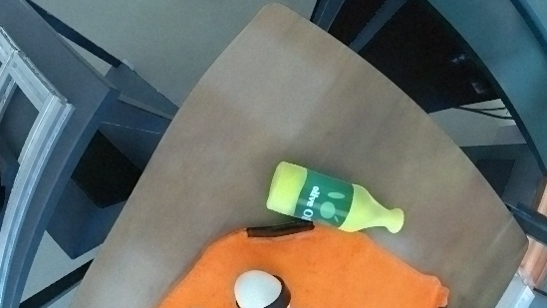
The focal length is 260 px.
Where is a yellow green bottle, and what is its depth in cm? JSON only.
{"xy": [346, 203], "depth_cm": 16.0}
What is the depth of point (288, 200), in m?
0.16
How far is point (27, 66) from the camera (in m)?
0.17
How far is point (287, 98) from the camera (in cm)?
19.5
